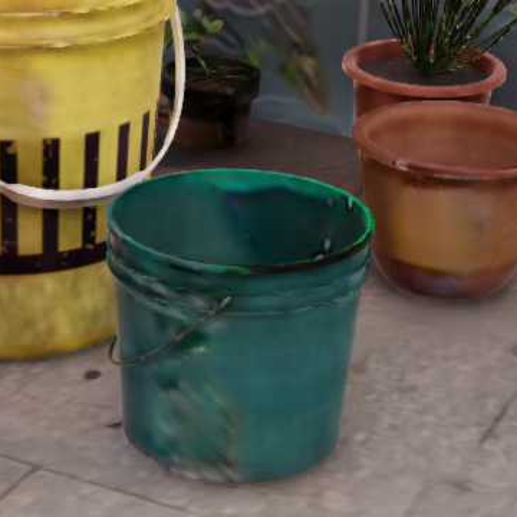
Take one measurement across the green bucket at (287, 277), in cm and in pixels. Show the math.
Actual span ≈ 19.0 cm
Opposite edges: (116, 326), (355, 326)
Span in the image = 355 - 116 = 239 px
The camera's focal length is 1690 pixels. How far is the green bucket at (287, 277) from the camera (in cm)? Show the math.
Distance from the camera = focal length × actual span / span in the image = 1690 × 19.0 / 239 = 134.4 cm
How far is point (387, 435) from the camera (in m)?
1.418
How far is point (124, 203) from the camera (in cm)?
138.5
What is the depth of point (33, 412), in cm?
143.6
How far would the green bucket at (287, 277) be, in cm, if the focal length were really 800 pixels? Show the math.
Distance from the camera = focal length × actual span / span in the image = 800 × 19.0 / 239 = 63.6 cm
